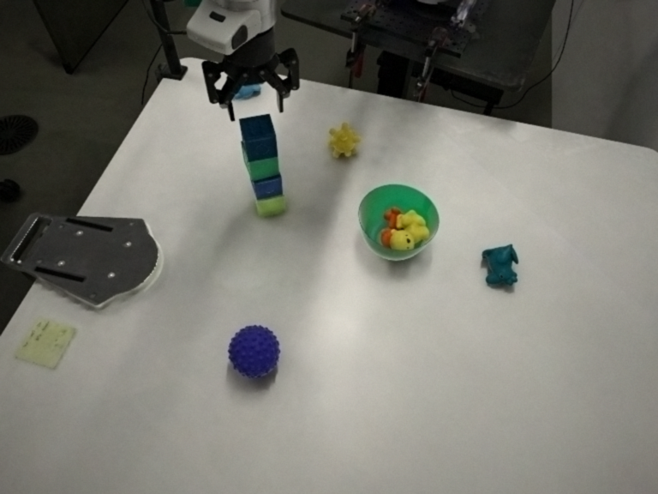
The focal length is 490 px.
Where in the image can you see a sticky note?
(55, 336)

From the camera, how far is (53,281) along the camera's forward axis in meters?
0.888

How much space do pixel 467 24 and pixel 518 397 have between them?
2.836 ft

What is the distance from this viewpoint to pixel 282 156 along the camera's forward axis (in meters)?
1.095

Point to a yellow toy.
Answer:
[409, 225]

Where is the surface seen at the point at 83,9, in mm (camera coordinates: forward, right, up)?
(2106, -1048, 1015)

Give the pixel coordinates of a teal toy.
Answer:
(502, 257)

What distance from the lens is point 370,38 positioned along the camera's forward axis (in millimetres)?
1161

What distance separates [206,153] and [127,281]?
345 millimetres

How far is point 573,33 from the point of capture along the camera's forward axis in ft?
6.804

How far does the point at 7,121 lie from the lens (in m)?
1.962

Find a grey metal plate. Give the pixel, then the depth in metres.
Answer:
(103,259), 0.916 metres

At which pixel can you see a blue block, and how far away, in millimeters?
(265,143), 846 millimeters

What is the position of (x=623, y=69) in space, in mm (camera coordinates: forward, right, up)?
(1500, 895, 541)

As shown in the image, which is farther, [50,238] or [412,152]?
[412,152]

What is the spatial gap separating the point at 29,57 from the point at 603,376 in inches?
96.82

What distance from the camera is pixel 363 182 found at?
1067 mm

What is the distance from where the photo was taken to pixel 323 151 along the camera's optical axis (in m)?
1.108

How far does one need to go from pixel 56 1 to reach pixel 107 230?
150.7cm

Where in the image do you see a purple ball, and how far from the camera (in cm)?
(246, 356), 77.3 cm

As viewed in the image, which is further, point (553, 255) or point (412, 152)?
point (412, 152)

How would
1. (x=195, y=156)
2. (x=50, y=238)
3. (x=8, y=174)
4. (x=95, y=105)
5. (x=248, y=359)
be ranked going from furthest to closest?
(x=95, y=105) > (x=8, y=174) > (x=195, y=156) > (x=50, y=238) > (x=248, y=359)

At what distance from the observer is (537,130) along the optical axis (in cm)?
117.1
